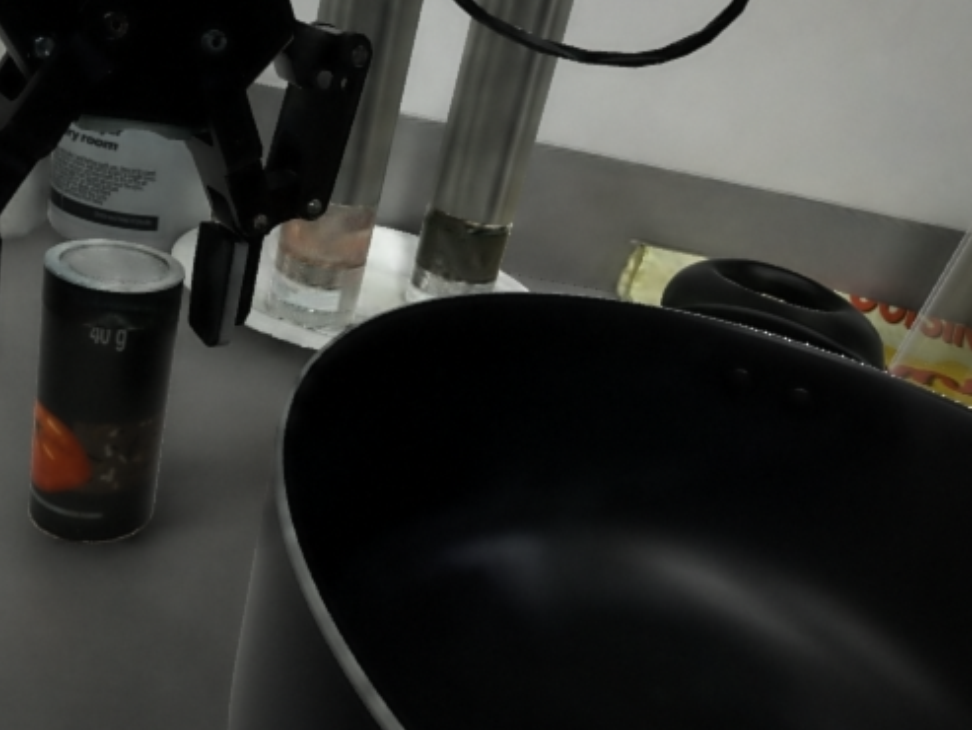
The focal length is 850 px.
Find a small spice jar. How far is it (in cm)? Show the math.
Location: (83, 446)
Opposite edges: (33, 420), (163, 433)
Span in pixels = √((163 − 33)² + (433 − 420)²) = 131 px
Real span ≈ 3.9 cm
Distance = focal length × real span ÷ span in pixels = 850 × 3.9 ÷ 131 = 25.3 cm
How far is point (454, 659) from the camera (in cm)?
26.2
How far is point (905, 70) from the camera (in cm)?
63.5
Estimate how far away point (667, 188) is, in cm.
63.4
